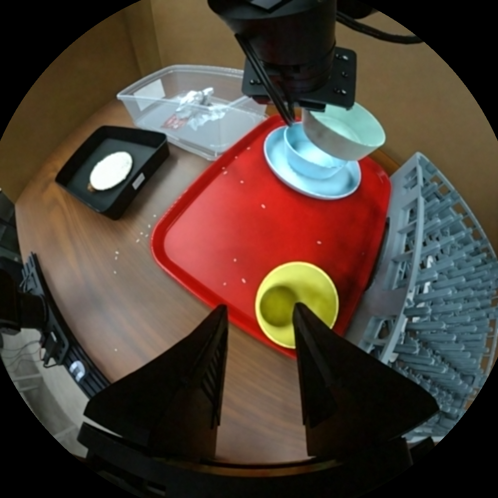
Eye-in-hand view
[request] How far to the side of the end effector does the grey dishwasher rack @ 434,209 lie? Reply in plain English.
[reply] I'd say 39.2 centimetres right.
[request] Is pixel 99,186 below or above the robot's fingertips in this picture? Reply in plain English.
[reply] In the picture, pixel 99,186 is above the robot's fingertips.
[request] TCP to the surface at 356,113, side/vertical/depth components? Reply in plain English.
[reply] It needs 14.9 centimetres right, 16.9 centimetres up and 20.1 centimetres forward.
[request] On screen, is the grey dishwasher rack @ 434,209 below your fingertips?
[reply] No.
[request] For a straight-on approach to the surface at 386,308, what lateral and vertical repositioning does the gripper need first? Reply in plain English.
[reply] 14.8 centimetres right and 6.1 centimetres down, roughly.
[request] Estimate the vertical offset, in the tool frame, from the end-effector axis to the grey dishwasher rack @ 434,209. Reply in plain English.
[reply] Roughly 3.6 centimetres up.
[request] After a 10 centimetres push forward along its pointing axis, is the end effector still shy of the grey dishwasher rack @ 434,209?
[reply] Yes.
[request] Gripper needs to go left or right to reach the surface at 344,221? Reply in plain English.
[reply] Right, that's it.
